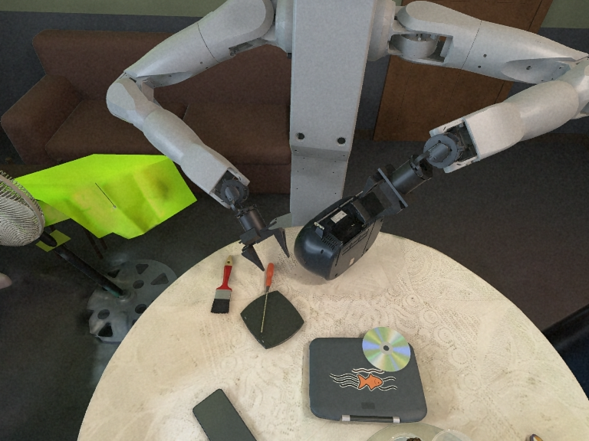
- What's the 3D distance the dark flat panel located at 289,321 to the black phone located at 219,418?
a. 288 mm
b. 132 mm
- a
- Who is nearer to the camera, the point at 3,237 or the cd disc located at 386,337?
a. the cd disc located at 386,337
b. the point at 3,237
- a
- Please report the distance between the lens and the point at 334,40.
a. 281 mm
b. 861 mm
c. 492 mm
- b
